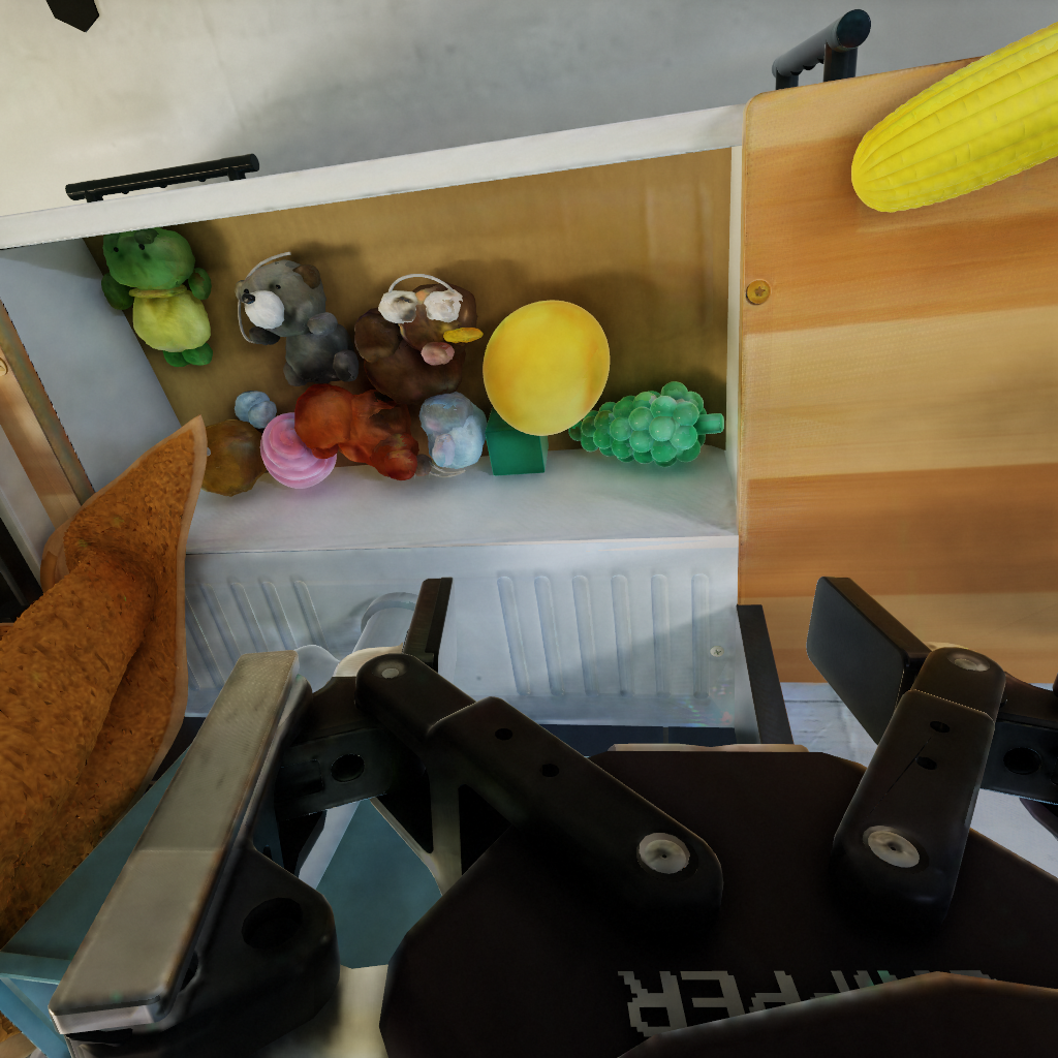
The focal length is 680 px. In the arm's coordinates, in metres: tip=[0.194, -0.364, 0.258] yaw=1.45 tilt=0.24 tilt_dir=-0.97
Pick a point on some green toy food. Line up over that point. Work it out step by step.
Green toy food: at (616, 428)
Where the gripper would land: (641, 352)
Error right in the picture ~ -0.010 m
Error up in the picture ~ -0.032 m
Picture right, in the arm's axes = (cos(yaw), sin(yaw)) = (cos(1.45), sin(1.45)) = (0.121, 0.993)
Picture up, in the arm's axes = (-sin(yaw), cos(yaw)) = (-0.993, 0.121)
Move = error right * picture right + error up * picture up = -0.010 * (0.121, 0.993) + (-0.032) * (-0.993, 0.121) = (0.031, -0.014) m
Target = tip + move = (0.194, -0.364) + (0.031, -0.014) = (0.225, -0.378) m
Length of the move = sqrt(0.031**2 + (-0.014)**2) = 0.034 m
Lined up to begin with (within 0.02 m)? 0.034 >= 0.02, so no
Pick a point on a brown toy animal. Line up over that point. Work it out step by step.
Brown toy animal: at (416, 361)
Where the gripper would land: (641, 352)
Error right in the picture ~ -0.113 m
Error up in the picture ~ 0.000 m
Picture right, in the arm's axes = (cos(yaw), sin(yaw)) = (cos(1.45), sin(1.45)) = (0.121, 0.993)
Picture up, in the arm's axes = (-sin(yaw), cos(yaw)) = (-0.993, 0.121)
Move = error right * picture right + error up * picture up = -0.113 * (0.121, 0.993) + 0.000 * (-0.993, 0.121) = (-0.014, -0.112) m
Target = tip + move = (0.194, -0.364) + (-0.014, -0.112) = (0.180, -0.476) m
Length of the move = sqrt((-0.014)**2 + (-0.112)**2) = 0.113 m
Lined up to begin with (within 0.02 m)? 0.113 >= 0.02, so no
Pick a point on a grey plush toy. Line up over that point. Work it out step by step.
Grey plush toy: at (289, 288)
Where the gripper would land: (641, 352)
Error right in the picture ~ -0.172 m
Error up in the picture ~ 0.034 m
Picture right, in the arm's axes = (cos(yaw), sin(yaw)) = (cos(1.45), sin(1.45)) = (0.121, 0.993)
Picture up, in the arm's axes = (-sin(yaw), cos(yaw)) = (-0.993, 0.121)
Move = error right * picture right + error up * picture up = -0.172 * (0.121, 0.993) + 0.034 * (-0.993, 0.121) = (-0.055, -0.167) m
Target = tip + move = (0.194, -0.364) + (-0.055, -0.167) = (0.139, -0.531) m
Length of the move = sqrt((-0.055)**2 + (-0.167)**2) = 0.176 m
Lined up to begin with (within 0.02 m)? 0.176 >= 0.02, so no
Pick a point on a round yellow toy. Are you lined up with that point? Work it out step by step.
Round yellow toy: at (545, 359)
Where the gripper would land: (641, 352)
Error right in the picture ~ -0.044 m
Error up in the picture ~ 0.011 m
Picture right, in the arm's axes = (cos(yaw), sin(yaw)) = (cos(1.45), sin(1.45)) = (0.121, 0.993)
Picture up, in the arm's axes = (-sin(yaw), cos(yaw)) = (-0.993, 0.121)
Move = error right * picture right + error up * picture up = -0.044 * (0.121, 0.993) + 0.011 * (-0.993, 0.121) = (-0.016, -0.042) m
Target = tip + move = (0.194, -0.364) + (-0.016, -0.042) = (0.178, -0.406) m
Length of the move = sqrt((-0.016)**2 + (-0.042)**2) = 0.045 m
Lined up (within 0.02 m)? 0.045 >= 0.02, so no
